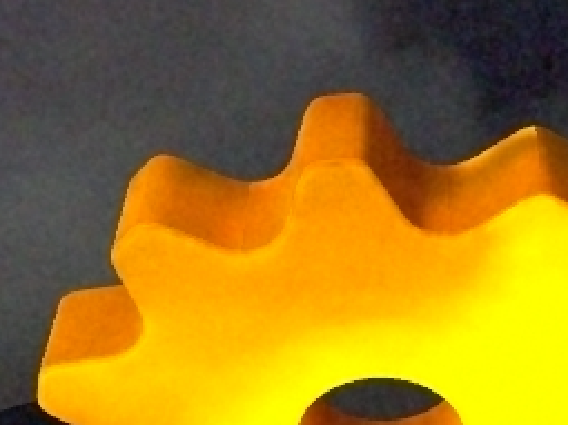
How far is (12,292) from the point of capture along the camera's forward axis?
18.1 cm

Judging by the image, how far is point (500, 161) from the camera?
11.0 centimetres

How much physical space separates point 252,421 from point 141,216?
20 mm

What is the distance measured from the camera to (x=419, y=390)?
0.613 ft

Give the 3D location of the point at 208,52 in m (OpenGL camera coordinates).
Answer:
(-0.008, 0.017, -0.160)

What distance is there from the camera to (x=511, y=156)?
0.358 feet

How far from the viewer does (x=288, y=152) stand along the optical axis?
0.17 meters

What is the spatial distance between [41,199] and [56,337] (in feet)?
0.18

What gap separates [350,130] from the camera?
0.11 m

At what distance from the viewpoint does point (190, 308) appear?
0.11 metres

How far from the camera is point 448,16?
15.5 centimetres

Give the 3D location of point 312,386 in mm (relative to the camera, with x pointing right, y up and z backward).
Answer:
(2, -13, -116)

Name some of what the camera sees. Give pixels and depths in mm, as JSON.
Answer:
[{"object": "yellow gear", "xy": [495, 332], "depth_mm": 111}]
